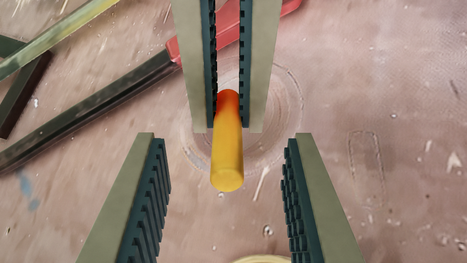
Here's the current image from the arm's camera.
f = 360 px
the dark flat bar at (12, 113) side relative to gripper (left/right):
Left
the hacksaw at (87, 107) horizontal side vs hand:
Left
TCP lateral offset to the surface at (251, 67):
8 millimetres to the right
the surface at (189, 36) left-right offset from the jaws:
9 millimetres to the left
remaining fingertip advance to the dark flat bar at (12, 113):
238 millimetres
